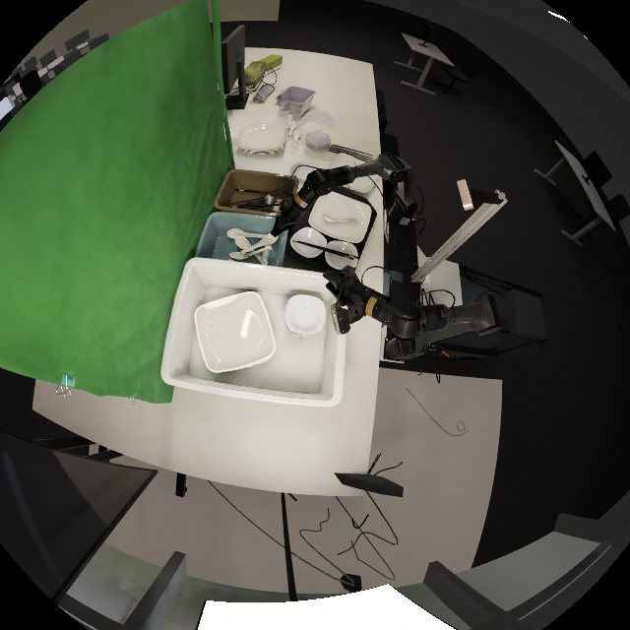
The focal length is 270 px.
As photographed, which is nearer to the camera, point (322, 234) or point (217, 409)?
point (217, 409)

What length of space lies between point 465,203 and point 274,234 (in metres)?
0.569

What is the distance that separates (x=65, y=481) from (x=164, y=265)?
24.37 inches

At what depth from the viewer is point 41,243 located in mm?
217

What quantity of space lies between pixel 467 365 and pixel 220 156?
2.032 m

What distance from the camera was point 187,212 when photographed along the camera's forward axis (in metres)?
0.731

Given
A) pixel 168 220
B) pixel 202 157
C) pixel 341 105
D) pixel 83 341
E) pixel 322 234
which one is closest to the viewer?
pixel 83 341

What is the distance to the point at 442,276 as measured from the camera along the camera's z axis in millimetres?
1075

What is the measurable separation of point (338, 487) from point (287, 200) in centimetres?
92.0

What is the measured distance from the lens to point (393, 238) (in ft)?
3.514

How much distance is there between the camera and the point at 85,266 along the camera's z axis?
326 mm

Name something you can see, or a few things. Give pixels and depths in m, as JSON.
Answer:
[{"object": "white plate", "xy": [336, 230], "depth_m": 1.037}]

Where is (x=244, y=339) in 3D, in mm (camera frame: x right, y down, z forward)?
(-224, 77, 830)

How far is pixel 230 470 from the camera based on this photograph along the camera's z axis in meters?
0.730

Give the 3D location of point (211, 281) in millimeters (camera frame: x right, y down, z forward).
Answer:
(-361, -118, 877)

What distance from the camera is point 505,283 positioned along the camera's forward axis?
1.167 m

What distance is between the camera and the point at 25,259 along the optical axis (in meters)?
0.190

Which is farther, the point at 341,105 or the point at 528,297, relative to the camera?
the point at 341,105
